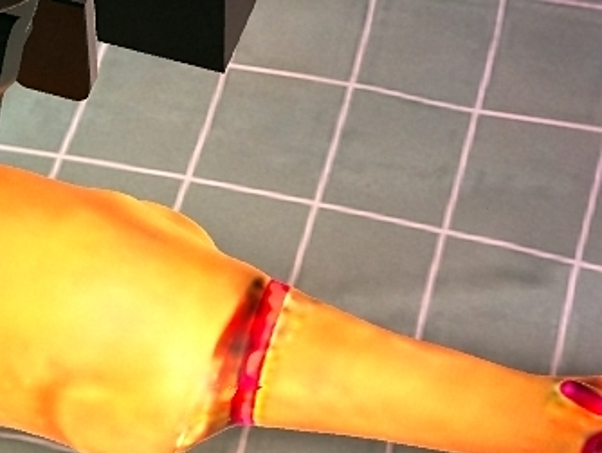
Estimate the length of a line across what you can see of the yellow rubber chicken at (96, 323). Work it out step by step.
Real size ≈ 7.0 cm
Opposite edges: (78, 451), (115, 191)
Size in the image = sqrt((115 - 78)^2 + (451 - 191)^2) = 263 px
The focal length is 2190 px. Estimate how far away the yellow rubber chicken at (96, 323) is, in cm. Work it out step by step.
Distance from the camera = focal length * real size / size in the image = 2190 * 7.0 / 263 = 58.3 cm
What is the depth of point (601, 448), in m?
0.57
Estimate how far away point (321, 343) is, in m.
0.57
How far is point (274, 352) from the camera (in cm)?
57.6
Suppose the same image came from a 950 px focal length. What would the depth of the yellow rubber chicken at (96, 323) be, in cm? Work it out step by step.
Distance from the camera = focal length * real size / size in the image = 950 * 7.0 / 263 = 25.3 cm
